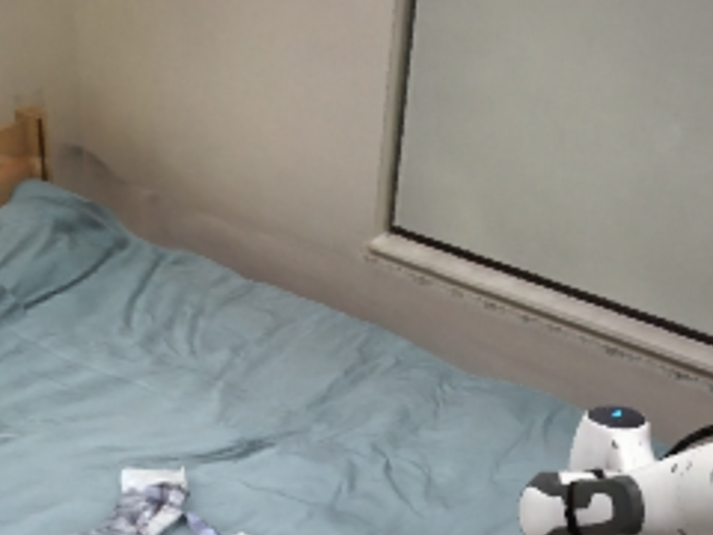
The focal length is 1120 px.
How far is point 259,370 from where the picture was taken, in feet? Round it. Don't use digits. Seven feet.
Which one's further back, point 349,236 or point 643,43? Point 349,236.
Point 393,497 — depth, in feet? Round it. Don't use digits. Six feet.
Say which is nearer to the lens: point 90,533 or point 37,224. Point 90,533.
